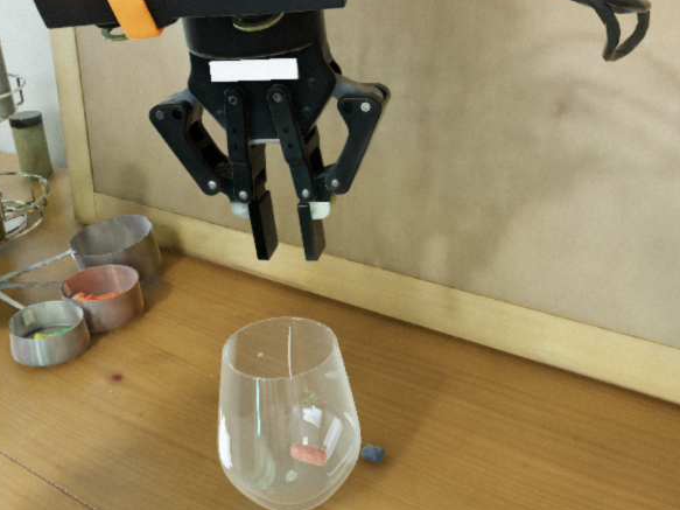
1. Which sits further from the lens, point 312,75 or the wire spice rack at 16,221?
the wire spice rack at 16,221
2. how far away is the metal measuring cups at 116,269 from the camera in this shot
76.0 cm
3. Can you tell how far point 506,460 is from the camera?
53.3 cm
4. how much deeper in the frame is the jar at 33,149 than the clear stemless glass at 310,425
61.6 cm
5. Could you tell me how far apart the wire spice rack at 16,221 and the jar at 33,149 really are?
16.3 cm
